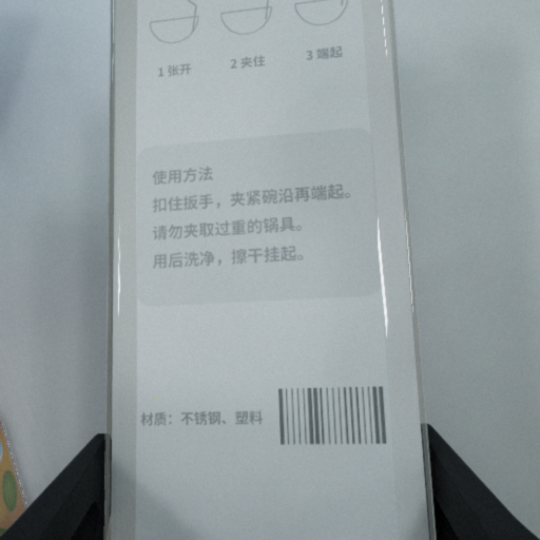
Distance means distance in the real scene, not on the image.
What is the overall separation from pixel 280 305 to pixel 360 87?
0.183 feet

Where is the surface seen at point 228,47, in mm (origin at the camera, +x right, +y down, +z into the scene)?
(-11, -56, 119)

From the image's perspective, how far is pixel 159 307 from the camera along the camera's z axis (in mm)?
113

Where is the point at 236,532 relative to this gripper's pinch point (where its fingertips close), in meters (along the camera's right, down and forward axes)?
(-0.005, 0.013, -0.017)

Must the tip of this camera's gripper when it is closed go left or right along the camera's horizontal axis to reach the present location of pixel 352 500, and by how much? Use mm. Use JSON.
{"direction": "right", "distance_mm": 20}

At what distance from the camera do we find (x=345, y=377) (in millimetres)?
105

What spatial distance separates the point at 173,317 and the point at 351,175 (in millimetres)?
54

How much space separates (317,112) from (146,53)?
4.8 cm

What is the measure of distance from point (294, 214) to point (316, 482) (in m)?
0.060

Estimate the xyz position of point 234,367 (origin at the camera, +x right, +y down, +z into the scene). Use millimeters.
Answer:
(-8, 22, 108)

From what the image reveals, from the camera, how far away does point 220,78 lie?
0.388 ft

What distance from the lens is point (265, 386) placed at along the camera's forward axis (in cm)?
10.7

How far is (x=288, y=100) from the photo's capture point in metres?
0.115

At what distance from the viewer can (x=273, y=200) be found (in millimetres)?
112

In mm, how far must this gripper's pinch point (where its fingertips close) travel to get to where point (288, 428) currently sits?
19

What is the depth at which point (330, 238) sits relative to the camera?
0.109 m

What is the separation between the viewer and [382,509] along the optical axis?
10.0cm

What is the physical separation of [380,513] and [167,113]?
0.105m

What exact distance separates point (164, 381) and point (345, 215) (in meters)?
0.057

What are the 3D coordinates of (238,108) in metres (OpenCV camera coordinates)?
(-0.008, -0.040, 0.117)

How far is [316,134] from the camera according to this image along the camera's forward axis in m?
0.113
